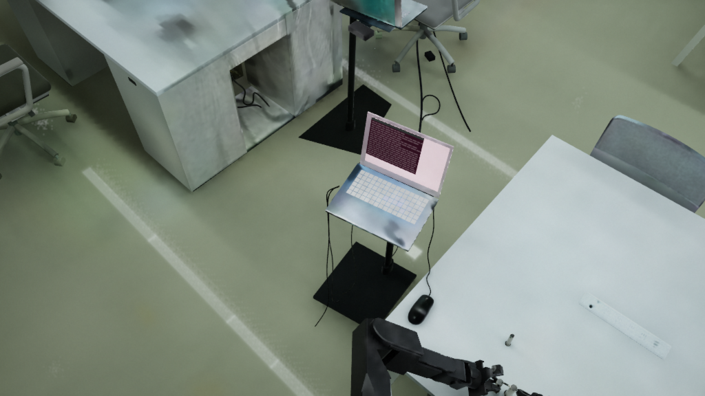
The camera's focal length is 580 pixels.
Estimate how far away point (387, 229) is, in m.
1.958
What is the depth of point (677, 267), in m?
2.068
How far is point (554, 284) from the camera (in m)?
2.027
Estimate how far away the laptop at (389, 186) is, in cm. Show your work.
Actual size ≈ 37.5 cm
Opposite edges: (369, 233), (414, 130)
Apparent size = √((414 − 369)² + (233 − 130)²) = 112 px
Depth = focal length × actual size / apparent size = 580 × 37.5 / 112 = 194.2 cm
